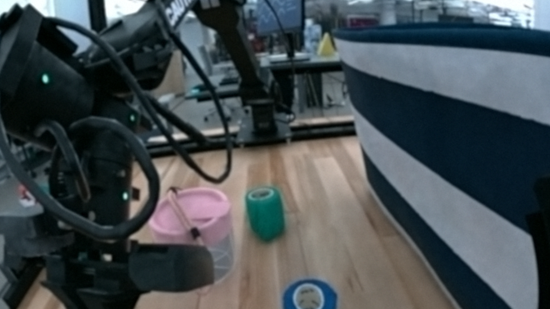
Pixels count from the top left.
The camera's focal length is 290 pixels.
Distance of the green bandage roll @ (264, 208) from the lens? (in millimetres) approximately 358mm
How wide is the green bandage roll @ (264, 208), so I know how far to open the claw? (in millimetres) approximately 48mm
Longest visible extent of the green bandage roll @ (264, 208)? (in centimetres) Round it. approximately 7cm
